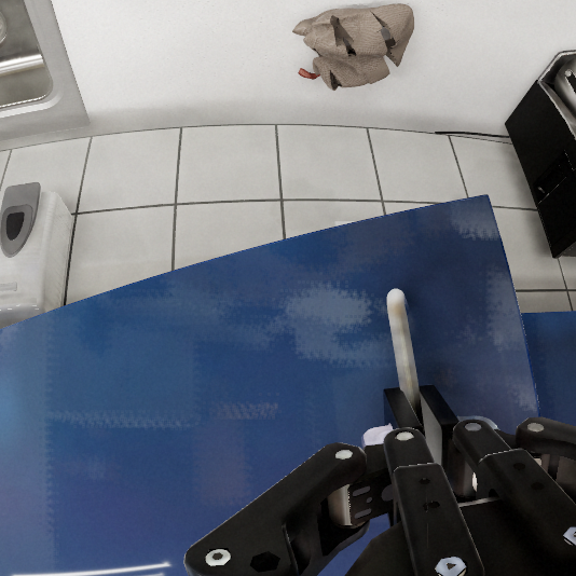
Q: Camera distance of the brown towel @ (341, 68)? (in centimetres) Just the number.
A: 71.8
Q: Pick the farther one: the point at (383, 505) or the point at (290, 103).
A: point at (290, 103)
Q: So how far away from us is the point at (177, 66) in this picture? (in centimetres) Just the number.
A: 74.8
Q: Camera-wise, the point at (139, 548) or the point at (293, 221), which is closer?
A: point at (139, 548)
